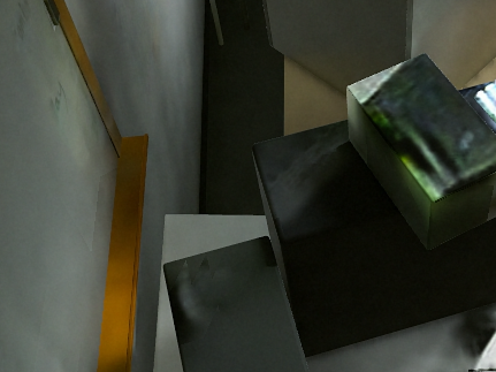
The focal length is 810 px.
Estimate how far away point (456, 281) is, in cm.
136.6
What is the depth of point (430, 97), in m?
1.098
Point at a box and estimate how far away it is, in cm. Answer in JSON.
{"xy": [389, 127], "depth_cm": 107.4}
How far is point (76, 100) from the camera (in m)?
1.277
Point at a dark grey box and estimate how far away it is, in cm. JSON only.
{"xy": [252, 316], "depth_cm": 110.2}
